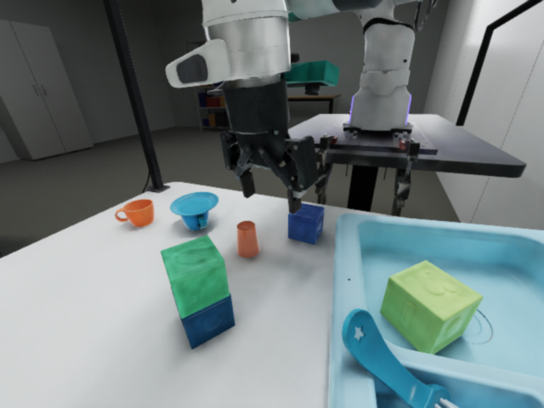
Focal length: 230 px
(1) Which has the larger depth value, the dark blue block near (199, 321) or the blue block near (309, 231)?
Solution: the blue block
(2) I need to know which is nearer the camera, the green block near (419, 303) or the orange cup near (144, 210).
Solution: the green block
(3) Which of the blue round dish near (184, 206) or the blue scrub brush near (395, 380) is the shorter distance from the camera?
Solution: the blue scrub brush
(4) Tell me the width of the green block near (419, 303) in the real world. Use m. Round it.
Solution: 0.08m
